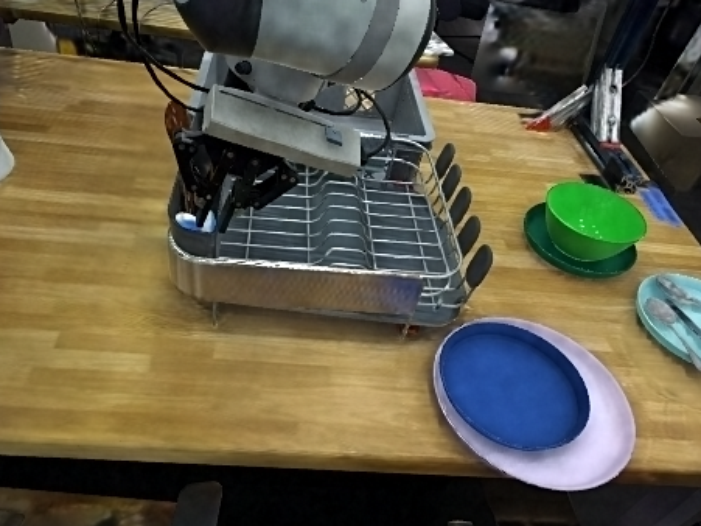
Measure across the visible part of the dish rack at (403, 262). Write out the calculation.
Real span ≈ 39.8 cm
Edge pixels: (174, 287), (478, 219)
Apparent span = √((478 - 174)² + (287 - 219)²) = 312 px
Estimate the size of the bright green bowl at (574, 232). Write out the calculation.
Real span ≈ 15.8 cm
Edge pixels: (547, 221), (646, 221)
Apparent span = 646 - 547 = 99 px
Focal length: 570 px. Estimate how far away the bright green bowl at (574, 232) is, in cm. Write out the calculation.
Distance from the camera = focal length × real span / apparent span = 570 × 15.8 / 99 = 91.0 cm
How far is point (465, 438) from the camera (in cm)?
64.6
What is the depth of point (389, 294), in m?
0.68
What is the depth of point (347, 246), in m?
0.83
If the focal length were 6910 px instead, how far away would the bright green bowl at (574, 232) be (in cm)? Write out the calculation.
Distance from the camera = focal length × real span / apparent span = 6910 × 15.8 / 99 = 1102.8 cm
